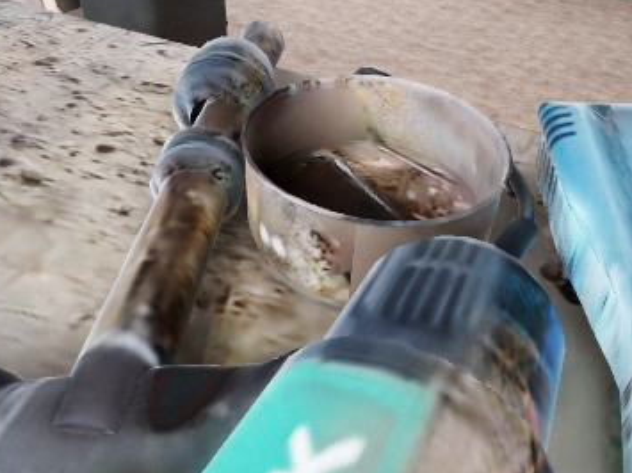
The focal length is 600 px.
In terms of depth, which comes first from the camera: the rusty tin can near <371, 160> or the spot at pixel <508, 347>? Answer in a sentence. Looking at the rusty tin can near <371, 160> and the spot at pixel <508, 347>, the camera sits closer to the spot at pixel <508, 347>.
Depth to the spot at pixel <460, 468>, please. [centimeters] Round it. Answer in a sentence. In camera coordinates, the spot at pixel <460, 468> has a depth of 11 centimeters.
What depth would a depth sensor at the camera report for the spot at pixel <107, 360>? [centimeters] Round it. Answer in a sentence. Seen from the camera, the spot at pixel <107, 360> lies at a depth of 17 centimeters.
Camera-to-spot at pixel <583, 136> range? [centimeters] Round it. Answer in a sentence. Measured from the camera, the spot at pixel <583, 136> is 23 centimeters away.
Depth reading at the spot at pixel <177, 450>? [centimeters] Round it. Answer in a sentence. The image puts the spot at pixel <177, 450> at a depth of 16 centimeters.
Between the spot at pixel <6, 379> and the spot at pixel <198, 130>, which is further from where the shot was taken? Answer in a sentence. Ranking the spot at pixel <198, 130> and the spot at pixel <6, 379> by depth, the farther comes out as the spot at pixel <198, 130>.
So how far is the rusty tin can near <371, 160> from the spot at pixel <583, 136>? [centimeters] Round it. Answer in a sentence. The rusty tin can near <371, 160> and the spot at pixel <583, 136> are 10 centimeters apart.
